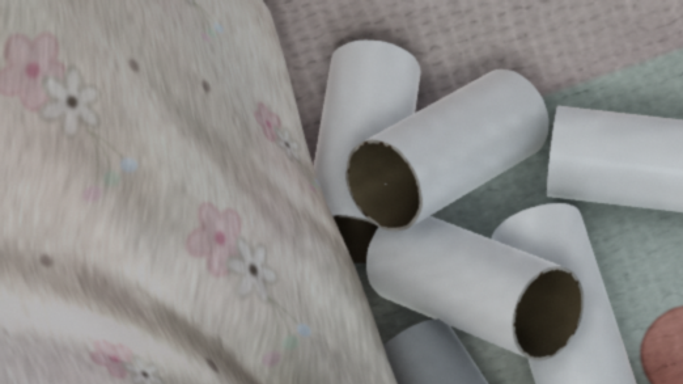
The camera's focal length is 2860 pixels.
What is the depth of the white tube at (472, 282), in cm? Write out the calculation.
Actual size ~ 10.7 cm
Opposite edges: (370, 242), (579, 325)
Size in the image = sqrt((579 - 370)**2 + (325 - 242)**2) = 225 px
Distance = focal length * actual size / size in the image = 2860 * 10.7 / 225 = 136.0 cm
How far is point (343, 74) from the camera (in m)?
1.34
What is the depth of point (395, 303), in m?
1.33
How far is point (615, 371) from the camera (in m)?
1.27
